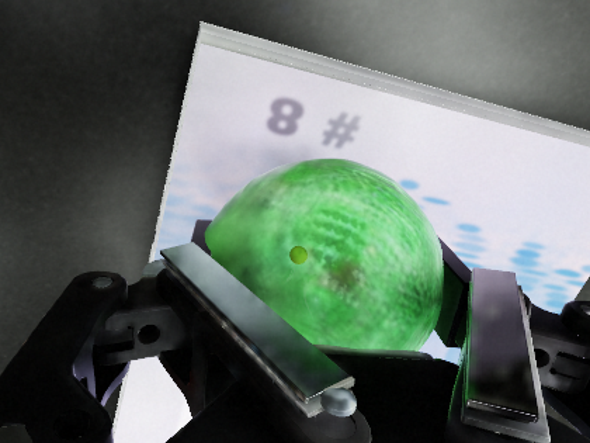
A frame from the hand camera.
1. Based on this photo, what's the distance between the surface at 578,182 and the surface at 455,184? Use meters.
0.056 meters
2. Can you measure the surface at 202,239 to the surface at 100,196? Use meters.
0.077 meters
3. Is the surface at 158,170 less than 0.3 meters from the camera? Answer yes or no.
Yes
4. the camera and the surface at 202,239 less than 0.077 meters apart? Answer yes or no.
No
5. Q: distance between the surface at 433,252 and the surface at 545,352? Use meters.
0.037 meters
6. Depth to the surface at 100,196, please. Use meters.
0.192 meters
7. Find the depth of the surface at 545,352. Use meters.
0.130 meters
